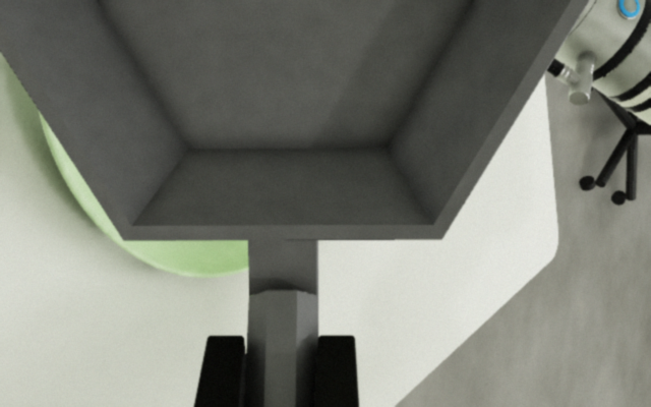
Give me the range from the camera to the point at (449, 115). Around 139 mm.
Give me the range from the camera to the point at (387, 4). Around 145 mm.
Give me the range from the camera to the point at (43, 201). Around 307 mm.
